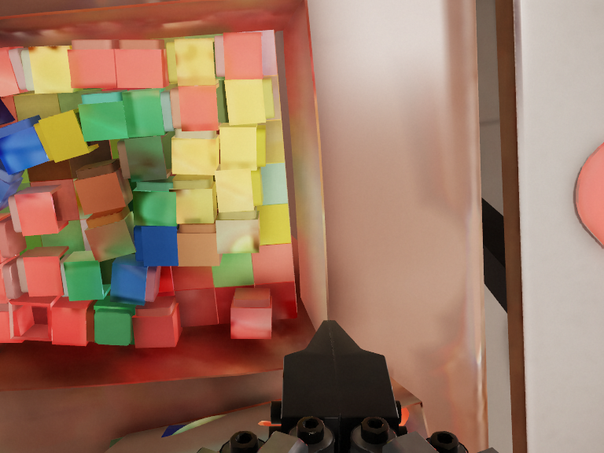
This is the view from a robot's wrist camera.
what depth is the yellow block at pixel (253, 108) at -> around 22.0 centimeters
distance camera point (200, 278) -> around 24.9 centimeters
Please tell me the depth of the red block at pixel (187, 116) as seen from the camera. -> around 22.0 centimeters
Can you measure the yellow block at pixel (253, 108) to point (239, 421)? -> around 13.3 centimeters
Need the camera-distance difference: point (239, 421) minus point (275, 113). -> around 4.0 centimeters
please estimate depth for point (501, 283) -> around 48.1 centimeters
